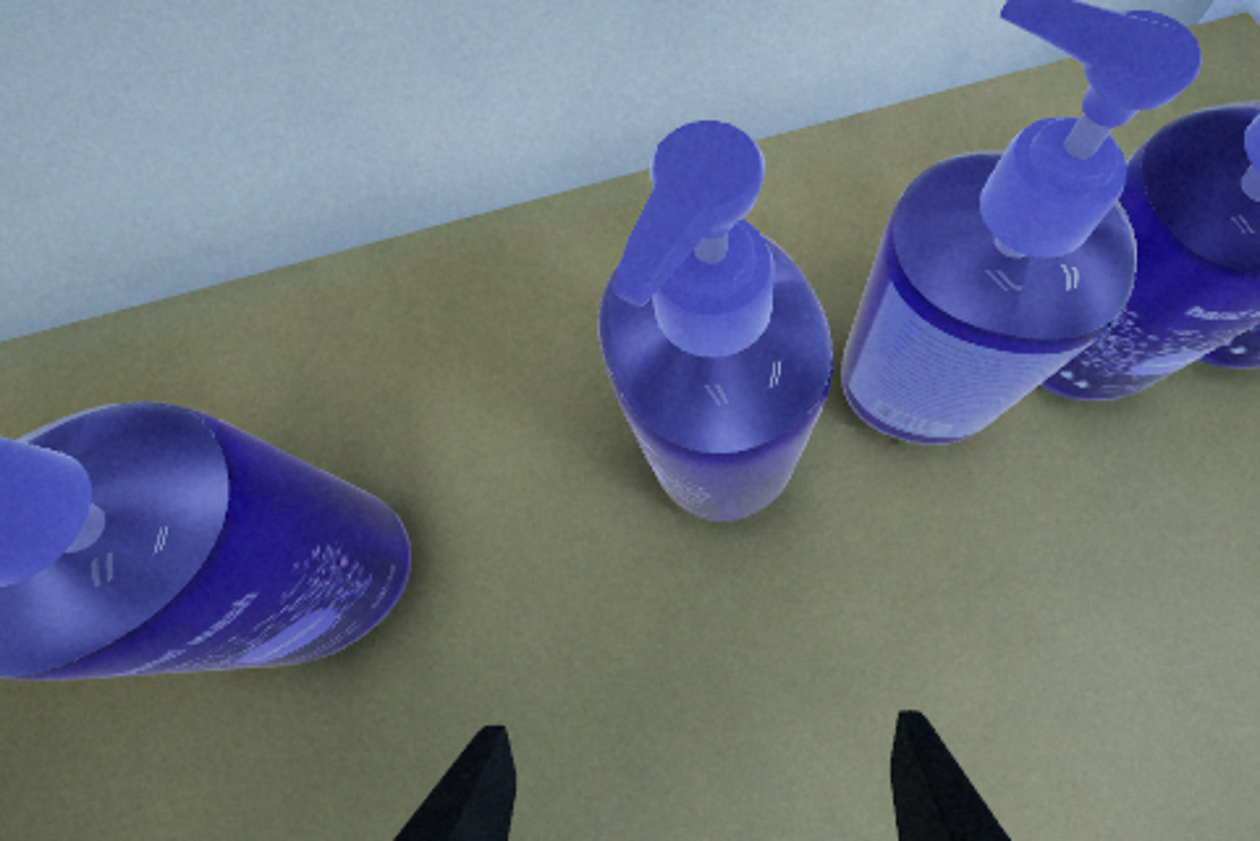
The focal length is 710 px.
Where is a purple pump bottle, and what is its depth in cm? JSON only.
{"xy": [148, 554], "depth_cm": 16.9}
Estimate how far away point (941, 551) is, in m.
0.301
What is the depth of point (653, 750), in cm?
27.1
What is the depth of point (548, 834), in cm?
26.0
